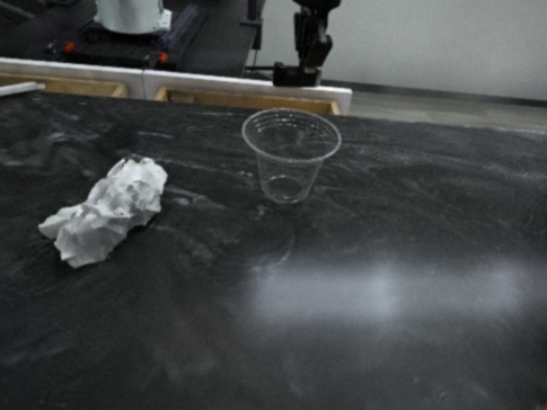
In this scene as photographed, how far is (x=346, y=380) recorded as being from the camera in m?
0.274

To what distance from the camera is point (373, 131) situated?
21.78 inches

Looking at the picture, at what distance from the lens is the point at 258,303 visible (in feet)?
1.046

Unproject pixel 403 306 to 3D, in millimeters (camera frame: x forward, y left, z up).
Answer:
(325, -114, -90)

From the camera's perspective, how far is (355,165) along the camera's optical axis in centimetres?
48.4

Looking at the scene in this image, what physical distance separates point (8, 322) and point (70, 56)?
0.809 metres

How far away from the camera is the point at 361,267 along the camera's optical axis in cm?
35.6

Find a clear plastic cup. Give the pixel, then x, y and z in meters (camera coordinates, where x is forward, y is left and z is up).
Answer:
[278,153], at (0.439, -0.006, 0.059)

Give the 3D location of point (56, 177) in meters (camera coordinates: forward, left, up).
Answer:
(0.421, 0.230, 0.029)

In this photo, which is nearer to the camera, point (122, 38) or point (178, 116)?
point (178, 116)

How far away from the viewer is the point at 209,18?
1.238 m

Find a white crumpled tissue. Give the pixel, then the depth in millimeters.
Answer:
[131, 184], 348 millimeters

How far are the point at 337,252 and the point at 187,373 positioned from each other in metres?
0.173

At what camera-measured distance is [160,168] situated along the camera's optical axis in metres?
0.388

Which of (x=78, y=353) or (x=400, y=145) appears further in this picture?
(x=400, y=145)

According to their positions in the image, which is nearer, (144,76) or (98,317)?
(98,317)

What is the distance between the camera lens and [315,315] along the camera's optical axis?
313mm

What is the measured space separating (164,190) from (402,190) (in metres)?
0.275

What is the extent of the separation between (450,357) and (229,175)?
0.293m
